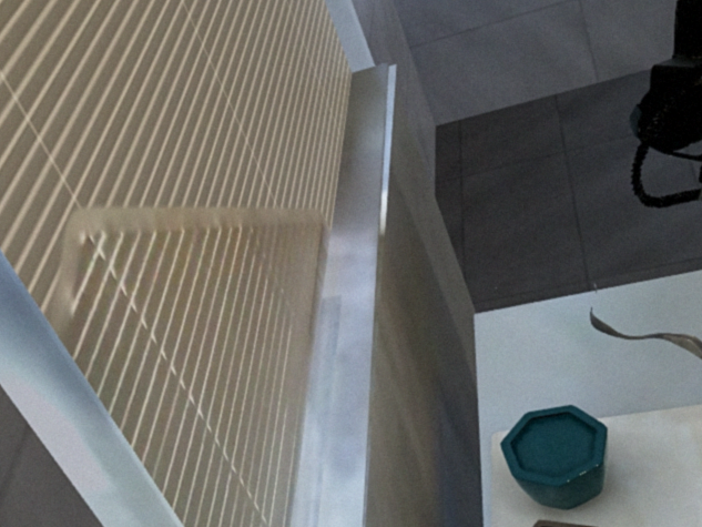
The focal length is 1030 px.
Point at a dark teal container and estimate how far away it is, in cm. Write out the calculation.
Location: (543, 441)
Opposite edges: (549, 408), (566, 510)
Span in the image = sqrt((566 - 549)**2 + (510 - 408)**2) = 103 px
Real span ~ 11.2 cm
Distance = focal length * real span / span in the image = 1030 * 11.2 / 103 = 112.0 cm
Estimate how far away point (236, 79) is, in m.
1.23
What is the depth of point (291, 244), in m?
1.29
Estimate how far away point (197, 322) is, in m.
0.97
